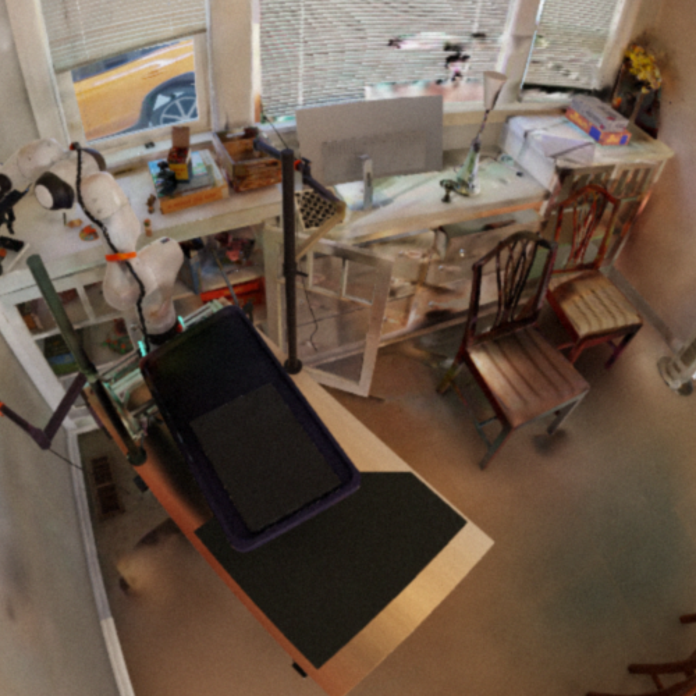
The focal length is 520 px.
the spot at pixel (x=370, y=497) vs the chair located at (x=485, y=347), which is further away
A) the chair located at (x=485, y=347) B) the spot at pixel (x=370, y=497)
A
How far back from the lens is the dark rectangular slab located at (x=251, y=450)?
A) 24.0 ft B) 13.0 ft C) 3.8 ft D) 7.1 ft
C
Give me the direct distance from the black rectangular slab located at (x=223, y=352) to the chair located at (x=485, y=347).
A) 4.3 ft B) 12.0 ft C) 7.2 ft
A
